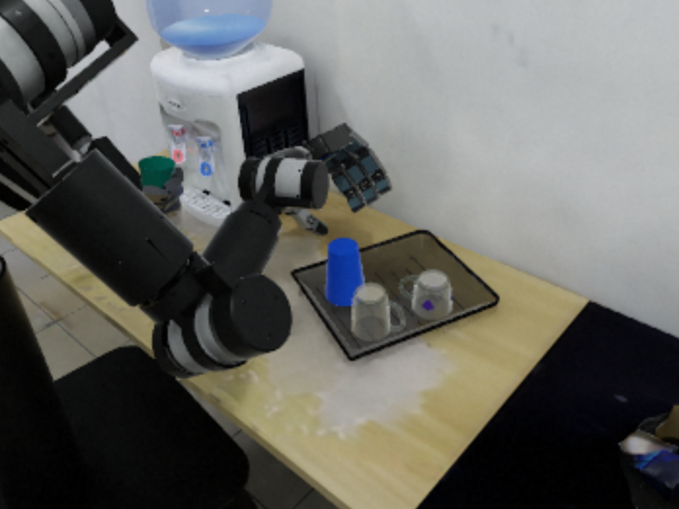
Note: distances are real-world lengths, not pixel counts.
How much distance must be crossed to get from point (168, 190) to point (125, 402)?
53.0 cm

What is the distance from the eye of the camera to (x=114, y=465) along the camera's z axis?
1374mm

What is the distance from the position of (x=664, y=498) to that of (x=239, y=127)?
0.975 m

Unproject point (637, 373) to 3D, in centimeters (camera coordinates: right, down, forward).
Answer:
(49.0, 19.2, 105.5)

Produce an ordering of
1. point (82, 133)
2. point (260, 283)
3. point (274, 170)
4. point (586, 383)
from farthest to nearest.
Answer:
point (82, 133)
point (586, 383)
point (274, 170)
point (260, 283)

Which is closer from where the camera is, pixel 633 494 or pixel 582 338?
pixel 633 494

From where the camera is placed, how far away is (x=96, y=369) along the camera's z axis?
160.0cm

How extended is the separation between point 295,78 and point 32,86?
891mm

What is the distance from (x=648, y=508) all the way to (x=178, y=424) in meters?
0.970

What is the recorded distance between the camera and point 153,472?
53.30 inches

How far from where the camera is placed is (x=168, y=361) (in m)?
0.641

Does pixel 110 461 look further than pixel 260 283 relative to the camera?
Yes

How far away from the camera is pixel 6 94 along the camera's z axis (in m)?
0.519

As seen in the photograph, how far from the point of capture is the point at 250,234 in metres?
0.735

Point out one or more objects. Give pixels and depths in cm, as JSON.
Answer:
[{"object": "plain clear glass mug", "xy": [373, 309], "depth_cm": 108.6}]

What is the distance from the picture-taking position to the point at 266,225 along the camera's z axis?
755 mm

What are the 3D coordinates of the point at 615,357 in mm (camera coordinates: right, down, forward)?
(468, 172, 1085)

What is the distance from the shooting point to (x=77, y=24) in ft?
1.770
